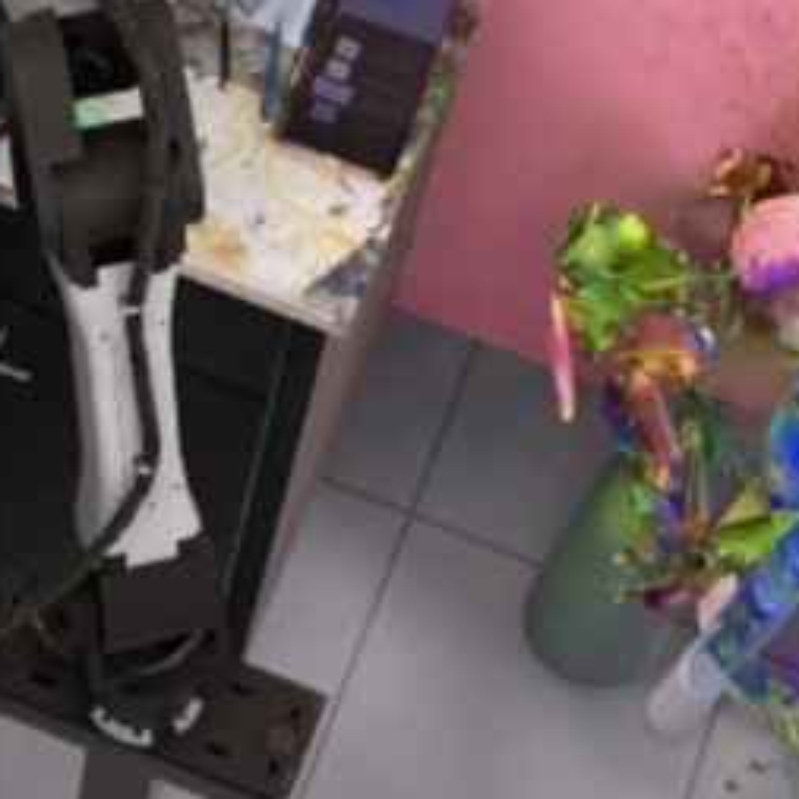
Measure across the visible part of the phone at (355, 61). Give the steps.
Physical size ≈ 8.4 cm
Edges: (316, 44), (429, 93)
Apparent size = sqrt((429 - 316)^2 + (93 - 44)^2) = 123 px
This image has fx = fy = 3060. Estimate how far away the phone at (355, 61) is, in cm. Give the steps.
Depth = focal length * physical size / apparent size = 3060 * 8.4 / 123 = 209.0 cm
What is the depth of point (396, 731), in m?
2.581
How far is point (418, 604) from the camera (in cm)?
264.7
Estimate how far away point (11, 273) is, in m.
2.102
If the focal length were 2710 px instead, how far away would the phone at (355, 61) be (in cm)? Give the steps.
Depth = focal length * physical size / apparent size = 2710 * 8.4 / 123 = 185.1 cm
